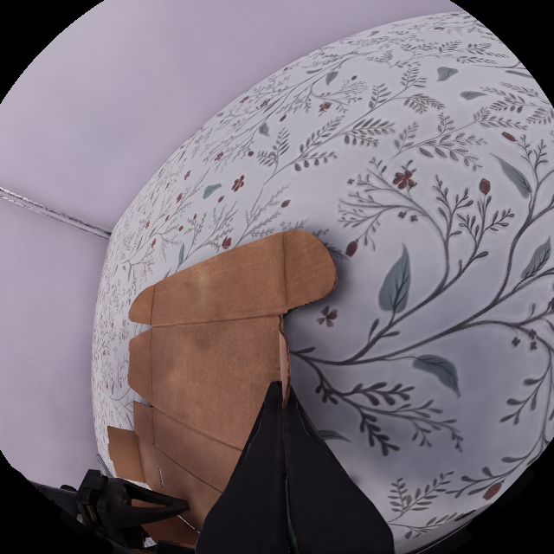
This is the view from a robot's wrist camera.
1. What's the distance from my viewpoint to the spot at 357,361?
It's 9.7 cm away.
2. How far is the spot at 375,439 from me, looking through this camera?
Roughly 7.9 cm from the viewpoint.
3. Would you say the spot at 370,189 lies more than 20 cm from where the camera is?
nope
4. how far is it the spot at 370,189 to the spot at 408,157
Roughly 3.3 cm.
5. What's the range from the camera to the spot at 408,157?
Its depth is about 10.4 cm.
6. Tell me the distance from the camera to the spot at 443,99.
9.2 cm or so.
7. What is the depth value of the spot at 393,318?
Looks like 9.3 cm.
